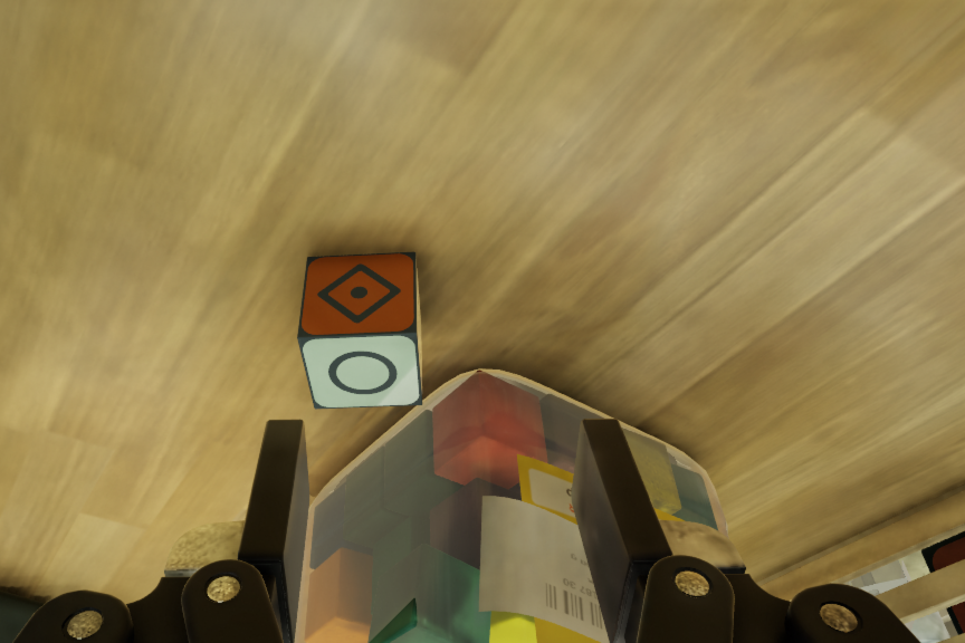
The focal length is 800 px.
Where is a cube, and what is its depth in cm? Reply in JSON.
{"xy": [344, 335], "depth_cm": 19.4}
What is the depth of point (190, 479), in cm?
29.8
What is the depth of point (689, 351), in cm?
24.3
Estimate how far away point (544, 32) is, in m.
0.169
